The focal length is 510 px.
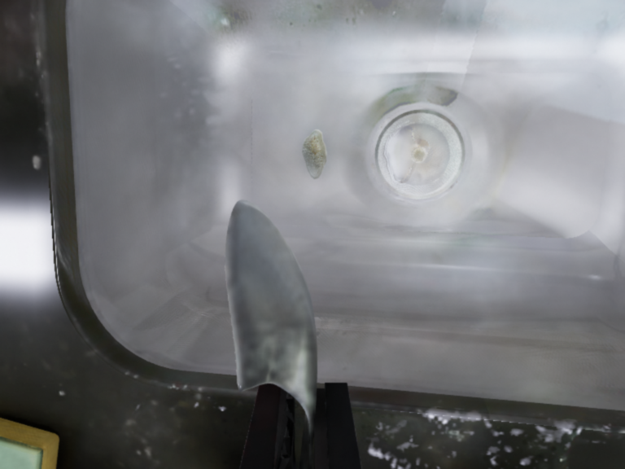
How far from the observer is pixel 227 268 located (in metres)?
0.108

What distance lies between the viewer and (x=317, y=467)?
0.115 m

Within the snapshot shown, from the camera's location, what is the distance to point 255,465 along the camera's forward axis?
114mm

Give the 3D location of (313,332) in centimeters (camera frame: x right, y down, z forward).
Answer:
(0.0, 2.5, 13.1)

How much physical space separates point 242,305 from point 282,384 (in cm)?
2.3

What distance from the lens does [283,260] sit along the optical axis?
5.26 inches

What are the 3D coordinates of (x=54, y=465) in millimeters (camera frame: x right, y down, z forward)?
(-162, 145, 319)

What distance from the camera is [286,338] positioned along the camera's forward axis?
117mm

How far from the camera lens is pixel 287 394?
14.1 cm

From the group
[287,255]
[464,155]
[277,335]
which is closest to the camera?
[277,335]

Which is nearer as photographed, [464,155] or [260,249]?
[260,249]

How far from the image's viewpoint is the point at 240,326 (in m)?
0.104

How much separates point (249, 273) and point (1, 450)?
0.924 ft

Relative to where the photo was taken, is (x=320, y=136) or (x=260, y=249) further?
(x=320, y=136)

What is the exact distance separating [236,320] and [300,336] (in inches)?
0.89

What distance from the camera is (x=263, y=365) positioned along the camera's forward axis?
10.8 cm

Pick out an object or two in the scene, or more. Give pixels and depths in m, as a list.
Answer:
- metal utensil (273, 273): 0.122 m

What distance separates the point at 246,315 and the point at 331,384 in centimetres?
5.0
